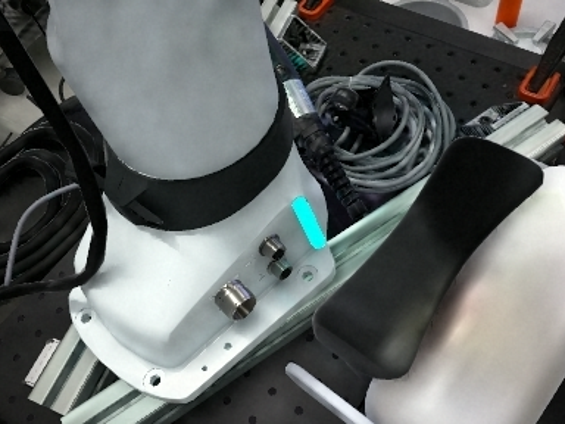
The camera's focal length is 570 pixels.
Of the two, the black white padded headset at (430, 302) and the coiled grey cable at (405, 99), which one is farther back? coiled grey cable
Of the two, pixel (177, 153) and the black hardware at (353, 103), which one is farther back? black hardware at (353, 103)
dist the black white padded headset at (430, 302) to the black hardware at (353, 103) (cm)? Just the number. 29.0
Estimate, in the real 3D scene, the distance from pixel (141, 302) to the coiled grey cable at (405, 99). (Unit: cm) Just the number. 31.4
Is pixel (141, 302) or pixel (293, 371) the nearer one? pixel (293, 371)
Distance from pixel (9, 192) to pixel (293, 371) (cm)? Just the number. 43.4
